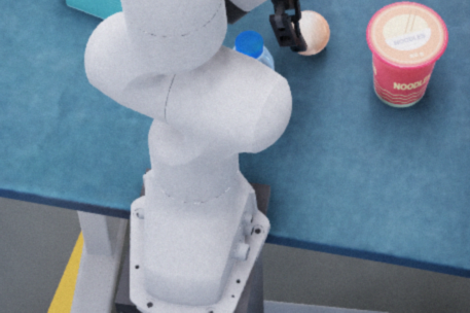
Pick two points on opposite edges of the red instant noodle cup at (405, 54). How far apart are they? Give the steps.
True size ≈ 10.3 cm
Opposite edges: (366, 36), (433, 67)
Size in pixels = √((433 − 366)² + (67 − 36)²) = 74 px
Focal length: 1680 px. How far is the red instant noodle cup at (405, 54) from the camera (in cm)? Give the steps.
Depth = focal length × true size ÷ size in pixels = 1680 × 10.3 ÷ 74 = 233.8 cm
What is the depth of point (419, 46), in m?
2.261
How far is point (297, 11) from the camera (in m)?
2.282
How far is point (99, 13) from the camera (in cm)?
244.1
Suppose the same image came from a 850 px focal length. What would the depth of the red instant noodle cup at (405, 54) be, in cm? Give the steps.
Depth = focal length × true size ÷ size in pixels = 850 × 10.3 ÷ 74 = 118.3 cm
